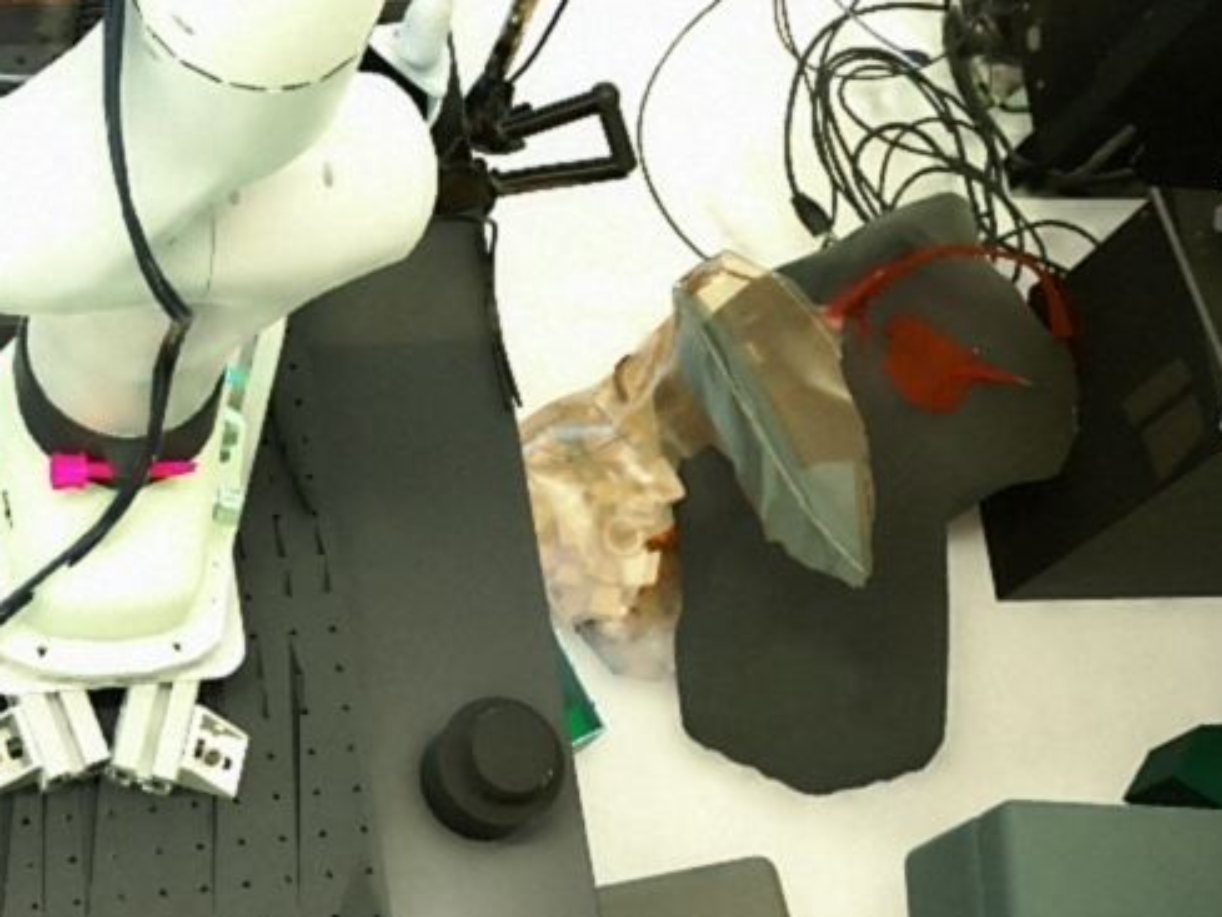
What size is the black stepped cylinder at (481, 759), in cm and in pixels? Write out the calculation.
Physical span ≈ 7.9 cm
Endpoints: (445, 723), (538, 816)
Span in the image = √((538 - 445)² + (816 - 723)²) = 132 px
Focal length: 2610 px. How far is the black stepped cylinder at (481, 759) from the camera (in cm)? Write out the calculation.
Distance = focal length × physical span / span in the image = 2610 × 7.9 / 132 = 156.2 cm
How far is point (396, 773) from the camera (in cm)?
161.7
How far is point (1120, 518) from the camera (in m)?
2.38
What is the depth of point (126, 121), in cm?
114.8
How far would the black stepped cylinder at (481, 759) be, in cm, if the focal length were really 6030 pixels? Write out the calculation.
Distance = focal length × physical span / span in the image = 6030 × 7.9 / 132 = 360.9 cm
